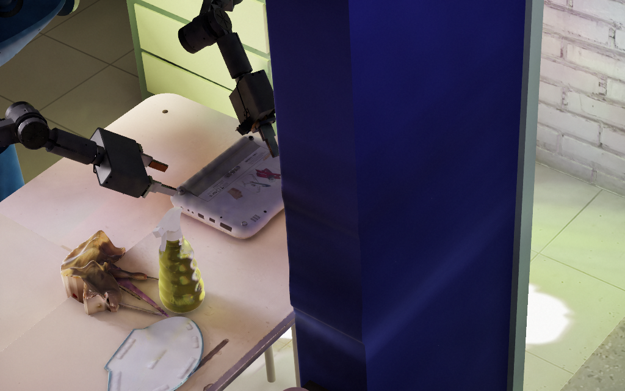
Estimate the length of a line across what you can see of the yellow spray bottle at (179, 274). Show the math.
Actual size ≈ 7.7 cm
Edges: (158, 281), (198, 269)
Size in the image = √((198 - 158)² + (281 - 269)²) = 42 px
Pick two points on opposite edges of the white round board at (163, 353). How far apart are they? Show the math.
Actual size ≈ 16.1 cm
Edges: (114, 353), (203, 353)
Size in the image = 203 - 114 = 89 px
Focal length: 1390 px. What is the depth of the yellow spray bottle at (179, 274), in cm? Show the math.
Distance = focal length × actual size / size in the image = 1390 × 7.7 / 42 = 254.8 cm
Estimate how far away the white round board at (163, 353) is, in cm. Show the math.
Distance = focal length × actual size / size in the image = 1390 × 16.1 / 89 = 251.4 cm
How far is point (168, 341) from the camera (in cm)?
251.1
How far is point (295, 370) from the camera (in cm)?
335.4
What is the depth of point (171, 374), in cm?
244.7
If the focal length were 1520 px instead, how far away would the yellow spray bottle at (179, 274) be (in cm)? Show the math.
Distance = focal length × actual size / size in the image = 1520 × 7.7 / 42 = 278.7 cm
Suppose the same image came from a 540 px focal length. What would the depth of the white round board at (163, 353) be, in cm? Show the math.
Distance = focal length × actual size / size in the image = 540 × 16.1 / 89 = 97.7 cm
